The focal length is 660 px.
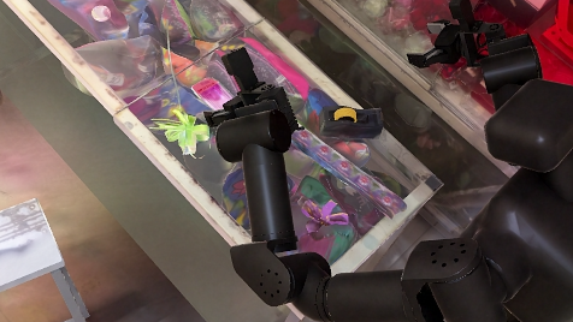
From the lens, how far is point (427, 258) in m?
0.928

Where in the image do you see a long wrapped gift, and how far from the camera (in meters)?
[315,153], 1.481 meters

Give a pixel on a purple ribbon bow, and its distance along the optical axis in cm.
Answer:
[342, 219], 137.7 cm

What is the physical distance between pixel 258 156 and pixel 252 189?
0.057 metres

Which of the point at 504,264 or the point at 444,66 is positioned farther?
the point at 444,66

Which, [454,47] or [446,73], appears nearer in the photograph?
[454,47]

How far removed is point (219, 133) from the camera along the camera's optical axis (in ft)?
3.861

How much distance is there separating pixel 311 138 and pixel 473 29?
1.415 ft

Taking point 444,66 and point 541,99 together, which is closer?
point 541,99

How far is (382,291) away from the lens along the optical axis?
98.7 cm

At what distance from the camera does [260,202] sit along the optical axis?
1.133 meters

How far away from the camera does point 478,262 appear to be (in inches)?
35.12

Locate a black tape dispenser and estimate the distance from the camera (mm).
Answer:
[364, 127], 1504 mm

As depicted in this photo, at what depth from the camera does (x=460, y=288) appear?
89.1cm

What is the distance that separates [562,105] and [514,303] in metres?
0.332

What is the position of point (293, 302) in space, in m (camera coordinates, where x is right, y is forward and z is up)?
(0.011, 1.097, -0.233)

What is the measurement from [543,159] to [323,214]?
0.570 meters

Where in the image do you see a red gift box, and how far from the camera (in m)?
(554, 36), 1.825 m

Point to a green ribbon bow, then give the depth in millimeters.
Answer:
[183,137], 1440 millimeters

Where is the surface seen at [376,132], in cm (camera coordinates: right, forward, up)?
(20.7, 152.0, 6.5)

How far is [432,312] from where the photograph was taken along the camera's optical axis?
96.8 centimetres

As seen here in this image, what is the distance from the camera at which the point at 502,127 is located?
36.77 inches
